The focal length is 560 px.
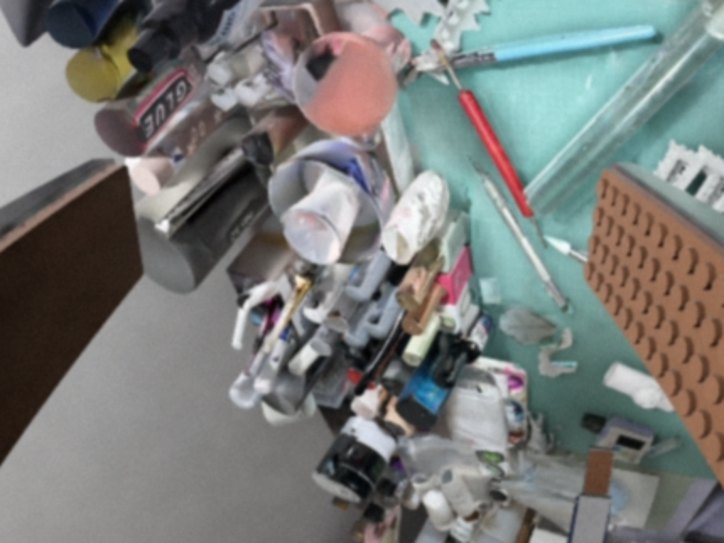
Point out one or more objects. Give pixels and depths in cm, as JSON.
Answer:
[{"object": "pink brush", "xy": [341, 91], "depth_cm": 24.0}]

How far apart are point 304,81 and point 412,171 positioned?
0.143m

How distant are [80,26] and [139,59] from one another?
2.10 inches

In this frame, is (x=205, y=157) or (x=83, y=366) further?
(x=83, y=366)

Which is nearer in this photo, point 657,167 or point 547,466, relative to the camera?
point 657,167

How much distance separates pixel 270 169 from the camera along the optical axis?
406mm

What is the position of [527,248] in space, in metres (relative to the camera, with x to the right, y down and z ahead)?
(0.112, -0.015, 0.365)

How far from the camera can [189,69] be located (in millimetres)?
320

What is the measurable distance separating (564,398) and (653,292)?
445mm

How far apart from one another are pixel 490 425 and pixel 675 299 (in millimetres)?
469

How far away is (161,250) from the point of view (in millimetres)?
350

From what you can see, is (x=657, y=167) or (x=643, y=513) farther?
(x=643, y=513)

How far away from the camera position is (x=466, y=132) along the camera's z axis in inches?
13.07

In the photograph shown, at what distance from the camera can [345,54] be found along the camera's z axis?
0.771 ft

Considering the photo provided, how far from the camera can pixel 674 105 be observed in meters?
0.255

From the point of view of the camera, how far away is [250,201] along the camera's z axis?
15.41 inches

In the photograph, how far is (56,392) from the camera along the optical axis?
1.309ft

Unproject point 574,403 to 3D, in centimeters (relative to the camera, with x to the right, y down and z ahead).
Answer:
(19.3, 12.0, 47.1)
